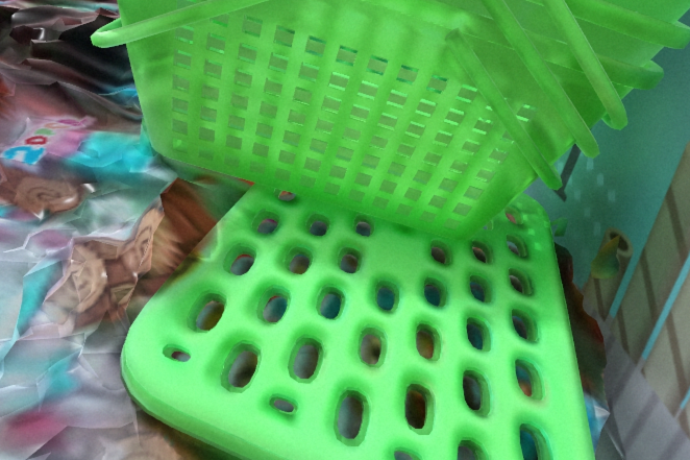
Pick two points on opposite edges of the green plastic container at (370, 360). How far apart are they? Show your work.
Actual span ~ 15.3 cm
Opposite edges: (122, 352), (578, 368)
Span in pixels = sqrt((578 - 122)**2 + (368 - 352)**2) = 456 px
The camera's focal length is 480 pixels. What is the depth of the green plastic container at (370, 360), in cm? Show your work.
Distance = focal length * actual span / span in pixels = 480 * 15.3 / 456 = 16.1 cm
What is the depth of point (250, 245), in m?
0.181
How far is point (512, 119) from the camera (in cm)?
16.0
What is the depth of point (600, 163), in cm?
22.0
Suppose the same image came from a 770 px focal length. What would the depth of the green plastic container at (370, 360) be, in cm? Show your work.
Distance = focal length * actual span / span in pixels = 770 * 15.3 / 456 = 25.8 cm
